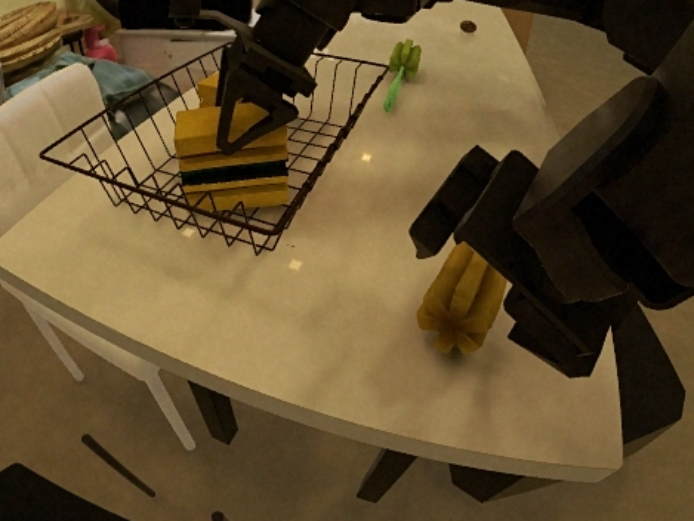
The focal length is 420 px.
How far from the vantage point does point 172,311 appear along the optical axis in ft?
1.010

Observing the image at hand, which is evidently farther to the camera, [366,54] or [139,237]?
[366,54]

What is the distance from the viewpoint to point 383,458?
0.638 m

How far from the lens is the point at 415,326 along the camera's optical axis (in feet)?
1.062

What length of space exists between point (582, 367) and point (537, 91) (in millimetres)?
715

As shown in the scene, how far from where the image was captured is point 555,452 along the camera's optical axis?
0.823 ft

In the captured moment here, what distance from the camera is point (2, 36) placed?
1033 millimetres

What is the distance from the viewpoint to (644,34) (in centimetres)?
43.4

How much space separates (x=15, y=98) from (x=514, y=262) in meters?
0.847

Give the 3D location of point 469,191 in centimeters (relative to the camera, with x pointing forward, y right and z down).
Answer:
(22.2, 6.8, -3.6)

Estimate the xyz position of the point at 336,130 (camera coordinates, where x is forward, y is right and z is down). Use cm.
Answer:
(53.7, -1.2, -17.2)

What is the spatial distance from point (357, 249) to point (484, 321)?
15.0cm

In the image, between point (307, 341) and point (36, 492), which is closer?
point (307, 341)

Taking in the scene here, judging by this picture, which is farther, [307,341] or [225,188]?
[225,188]

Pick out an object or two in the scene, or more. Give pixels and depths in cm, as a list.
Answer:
- black wire rack (330, 148): 34.6 cm

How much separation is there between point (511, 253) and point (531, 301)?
2.6cm

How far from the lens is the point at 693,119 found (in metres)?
0.090

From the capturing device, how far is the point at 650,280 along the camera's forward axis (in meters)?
0.145
